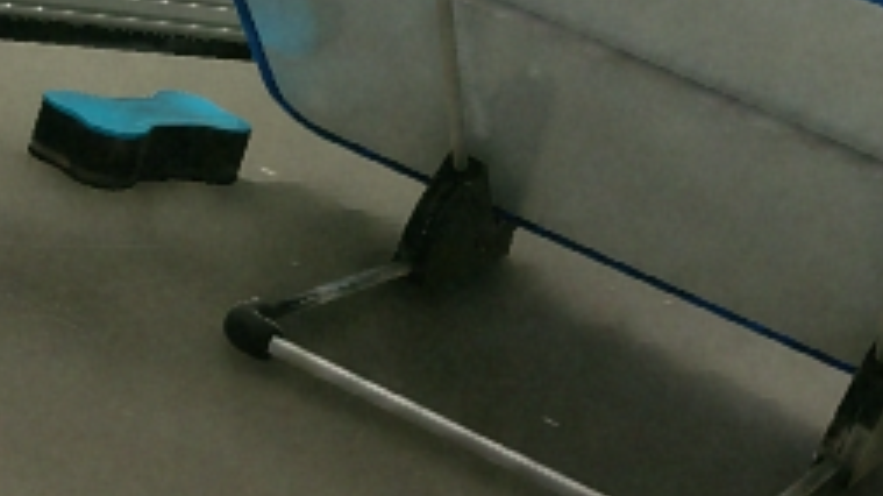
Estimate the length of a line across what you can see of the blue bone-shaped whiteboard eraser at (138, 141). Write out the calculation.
True size ~ 7.2 cm
Opposite edges: (31, 141), (246, 141)
Apparent size = 246 - 31 = 215 px
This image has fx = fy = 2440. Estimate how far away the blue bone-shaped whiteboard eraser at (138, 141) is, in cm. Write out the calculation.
Depth = focal length * true size / apparent size = 2440 * 7.2 / 215 = 81.7 cm
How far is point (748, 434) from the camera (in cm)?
73.1
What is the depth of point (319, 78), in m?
0.791
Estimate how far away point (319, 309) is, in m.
0.713
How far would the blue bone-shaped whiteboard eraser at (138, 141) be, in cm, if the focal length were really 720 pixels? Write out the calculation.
Depth = focal length * true size / apparent size = 720 * 7.2 / 215 = 24.1 cm
